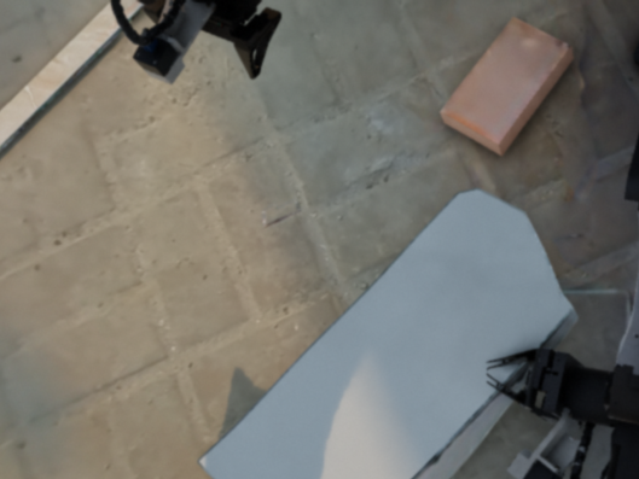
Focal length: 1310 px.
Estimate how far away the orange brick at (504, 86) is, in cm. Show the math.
Physical size ≈ 15.2 cm
Opposite edges: (468, 136), (545, 32)
Size in pixels = √((545 - 468)² + (136 - 32)²) = 129 px
Distance from the camera = focal length × physical size / size in pixels = 1310 × 15.2 / 129 = 154.4 cm
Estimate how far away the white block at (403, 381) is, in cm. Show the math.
Physical size ≈ 20.8 cm
Opposite edges: (338, 318), (474, 450)
Size in pixels = √((474 - 338)² + (450 - 318)²) = 190 px
Distance from the camera = focal length × physical size / size in pixels = 1310 × 20.8 / 190 = 143.4 cm
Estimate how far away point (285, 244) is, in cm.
161.0
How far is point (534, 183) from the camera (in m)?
1.552
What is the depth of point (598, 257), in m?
1.507
